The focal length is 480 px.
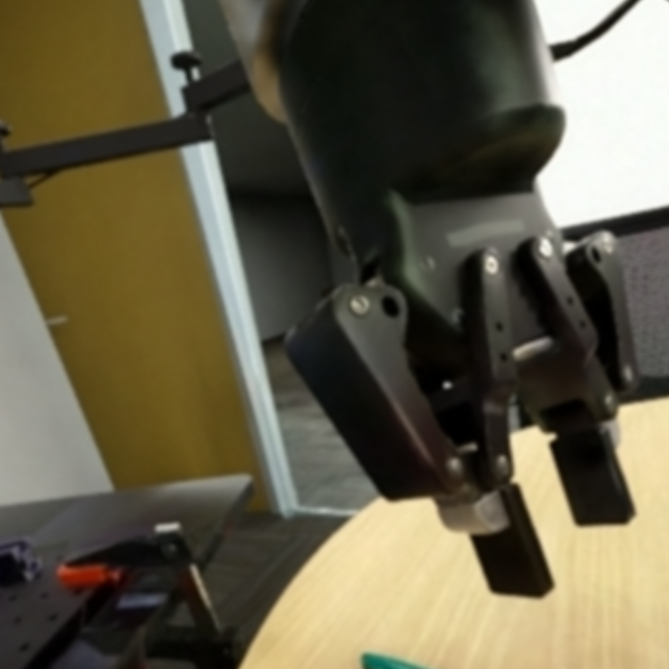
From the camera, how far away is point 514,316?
16.1 centimetres

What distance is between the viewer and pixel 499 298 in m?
0.149

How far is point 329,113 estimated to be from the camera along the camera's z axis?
15.9 centimetres

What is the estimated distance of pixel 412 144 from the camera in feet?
0.477

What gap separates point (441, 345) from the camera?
0.149m

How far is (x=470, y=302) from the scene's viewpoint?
148mm

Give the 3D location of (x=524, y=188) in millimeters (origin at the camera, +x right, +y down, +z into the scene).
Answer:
(62, -38, 183)

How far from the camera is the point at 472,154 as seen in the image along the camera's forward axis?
0.484 feet

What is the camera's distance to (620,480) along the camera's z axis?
0.163 meters

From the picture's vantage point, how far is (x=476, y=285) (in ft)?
0.485
